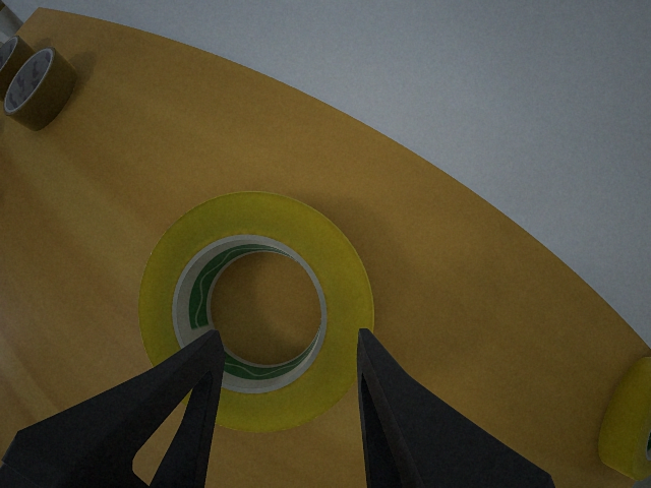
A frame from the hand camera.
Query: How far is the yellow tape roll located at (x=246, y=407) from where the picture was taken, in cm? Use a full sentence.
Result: From the lens, the yellow tape roll located at (x=246, y=407) is about 14.1 centimeters away.
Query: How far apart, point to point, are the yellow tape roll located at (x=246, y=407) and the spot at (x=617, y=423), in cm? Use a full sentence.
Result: In the real scene, the yellow tape roll located at (x=246, y=407) and the spot at (x=617, y=423) are separated by 33.1 centimeters, point to point.
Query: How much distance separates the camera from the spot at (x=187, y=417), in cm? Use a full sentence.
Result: The camera is separated from the spot at (x=187, y=417) by 8.1 centimeters.
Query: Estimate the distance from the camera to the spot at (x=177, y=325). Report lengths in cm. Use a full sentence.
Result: Seen from the camera, the spot at (x=177, y=325) lies at a depth of 14.7 centimeters.
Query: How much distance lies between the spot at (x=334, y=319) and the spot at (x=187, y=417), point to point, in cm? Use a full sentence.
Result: From the spot at (x=334, y=319) to the spot at (x=187, y=417) it is 8.5 centimeters.
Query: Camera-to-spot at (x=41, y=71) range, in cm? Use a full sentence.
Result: The z-distance from the camera to the spot at (x=41, y=71) is 21.5 centimeters.
